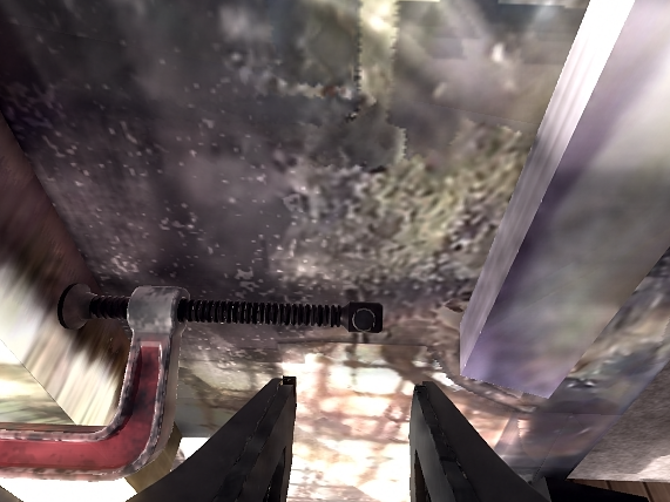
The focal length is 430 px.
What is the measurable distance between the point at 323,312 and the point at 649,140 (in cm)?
11.7

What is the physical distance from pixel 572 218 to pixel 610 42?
0.158ft

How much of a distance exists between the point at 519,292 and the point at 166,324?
0.419 ft

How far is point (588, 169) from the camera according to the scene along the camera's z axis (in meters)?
0.106

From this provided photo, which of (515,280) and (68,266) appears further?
(68,266)

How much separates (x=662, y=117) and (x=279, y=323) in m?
0.135

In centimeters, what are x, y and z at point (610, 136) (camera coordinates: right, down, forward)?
(6.8, -2.8, 10.0)

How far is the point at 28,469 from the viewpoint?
16.1 cm

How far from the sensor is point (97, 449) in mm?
163

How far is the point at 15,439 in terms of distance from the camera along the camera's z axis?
0.537ft

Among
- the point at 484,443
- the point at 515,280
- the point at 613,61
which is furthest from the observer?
the point at 515,280

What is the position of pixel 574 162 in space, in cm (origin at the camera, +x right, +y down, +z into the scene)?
(6.2, -2.3, 10.5)

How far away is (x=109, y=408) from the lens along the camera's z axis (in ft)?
0.676

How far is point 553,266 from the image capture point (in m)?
0.131

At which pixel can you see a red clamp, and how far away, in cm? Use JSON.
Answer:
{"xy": [83, 460], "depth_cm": 16.3}

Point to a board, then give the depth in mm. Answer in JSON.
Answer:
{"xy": [649, 90], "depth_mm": 91}

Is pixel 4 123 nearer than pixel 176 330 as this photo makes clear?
Yes

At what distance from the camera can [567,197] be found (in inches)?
4.45

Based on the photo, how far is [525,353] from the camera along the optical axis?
16.5 centimetres
